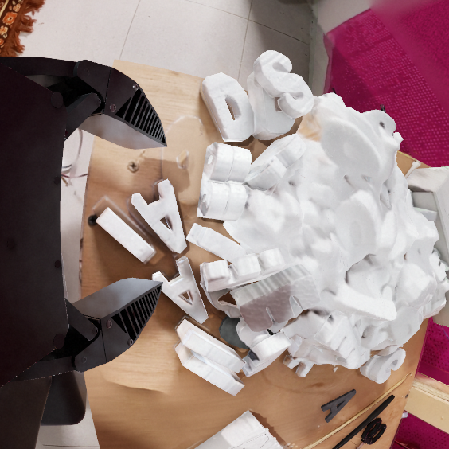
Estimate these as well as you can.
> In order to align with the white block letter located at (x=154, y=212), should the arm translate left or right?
left
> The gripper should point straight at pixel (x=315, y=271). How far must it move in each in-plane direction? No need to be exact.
10 centimetres to the right / 5 centimetres down
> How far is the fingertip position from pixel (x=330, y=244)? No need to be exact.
13 centimetres
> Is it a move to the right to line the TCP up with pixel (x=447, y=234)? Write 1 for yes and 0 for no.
1
